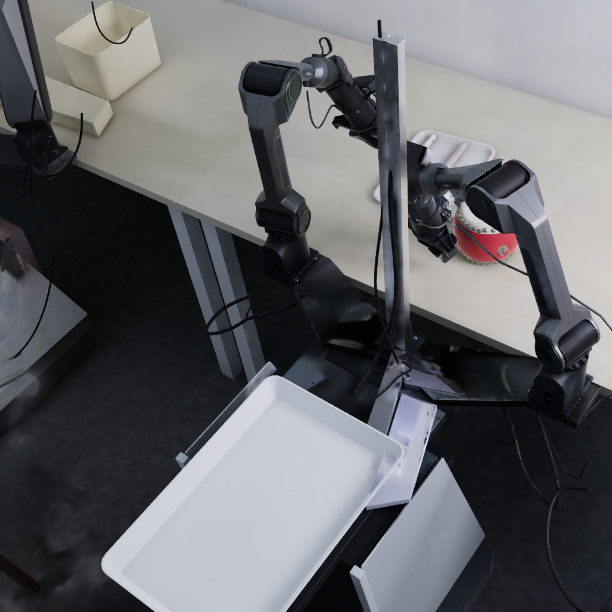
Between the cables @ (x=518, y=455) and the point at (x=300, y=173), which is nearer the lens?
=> cables @ (x=518, y=455)
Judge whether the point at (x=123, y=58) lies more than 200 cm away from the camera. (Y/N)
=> Y
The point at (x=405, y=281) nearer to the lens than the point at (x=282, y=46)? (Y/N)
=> Y
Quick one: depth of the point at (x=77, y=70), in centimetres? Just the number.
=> 240
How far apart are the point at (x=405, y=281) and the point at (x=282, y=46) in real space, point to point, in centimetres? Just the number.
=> 114
